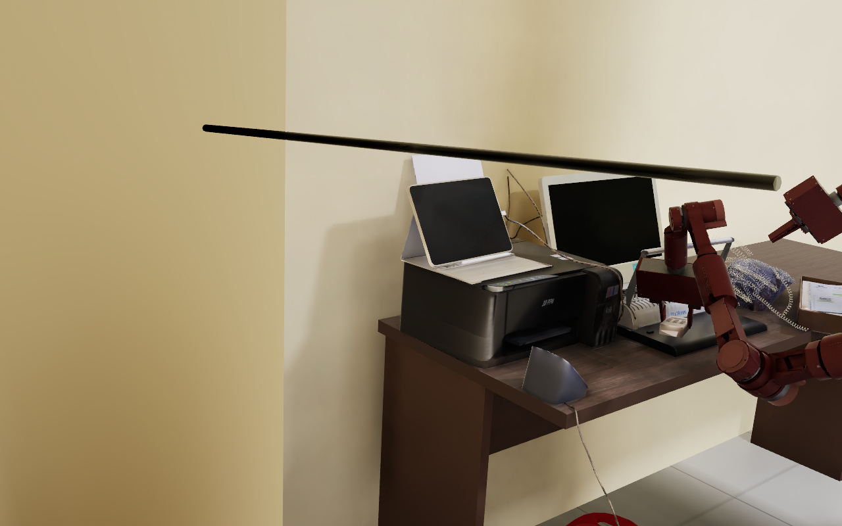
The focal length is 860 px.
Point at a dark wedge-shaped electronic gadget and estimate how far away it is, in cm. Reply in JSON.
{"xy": [559, 387], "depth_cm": 161.7}
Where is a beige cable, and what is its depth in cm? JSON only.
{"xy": [503, 212], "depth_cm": 199.3}
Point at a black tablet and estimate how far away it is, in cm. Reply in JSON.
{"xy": [439, 207], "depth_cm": 186.8}
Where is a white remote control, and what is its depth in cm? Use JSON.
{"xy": [676, 323], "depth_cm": 192.5}
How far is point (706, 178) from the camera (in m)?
1.024
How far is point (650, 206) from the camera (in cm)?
244.0
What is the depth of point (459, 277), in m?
1.759
